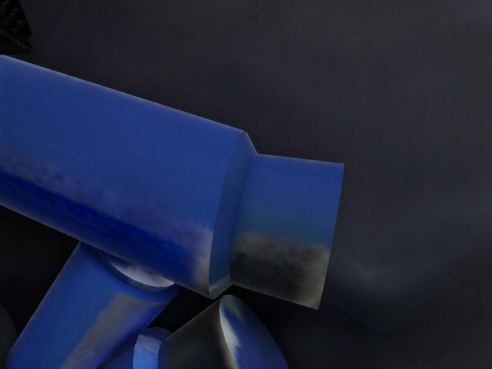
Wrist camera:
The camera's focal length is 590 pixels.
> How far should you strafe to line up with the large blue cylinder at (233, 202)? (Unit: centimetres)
6.2 cm right
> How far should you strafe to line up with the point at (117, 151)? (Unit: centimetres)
1.4 cm right
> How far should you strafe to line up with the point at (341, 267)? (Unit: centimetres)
11.0 cm right
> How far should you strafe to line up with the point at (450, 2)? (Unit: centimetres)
16.3 cm right
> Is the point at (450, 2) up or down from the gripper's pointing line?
Up
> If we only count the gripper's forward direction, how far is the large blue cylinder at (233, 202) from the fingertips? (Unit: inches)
About 2.5 in
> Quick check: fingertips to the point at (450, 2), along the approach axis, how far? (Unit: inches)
About 4.5 in
